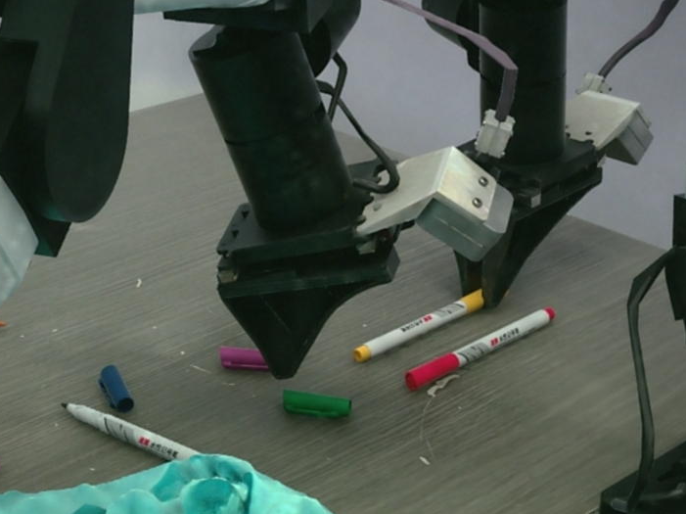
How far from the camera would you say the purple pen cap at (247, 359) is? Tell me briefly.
Close to 37.8 inches.
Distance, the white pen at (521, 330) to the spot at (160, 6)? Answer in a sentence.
The distance is about 17.7 inches.
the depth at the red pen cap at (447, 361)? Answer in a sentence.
It's roughly 37.7 inches from the lens.
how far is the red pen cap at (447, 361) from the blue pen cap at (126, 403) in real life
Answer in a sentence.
I get 7.9 inches.
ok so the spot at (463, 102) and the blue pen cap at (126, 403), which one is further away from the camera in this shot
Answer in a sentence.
That would be the spot at (463, 102).
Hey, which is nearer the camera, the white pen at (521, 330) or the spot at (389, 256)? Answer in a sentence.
The nearer one is the spot at (389, 256).
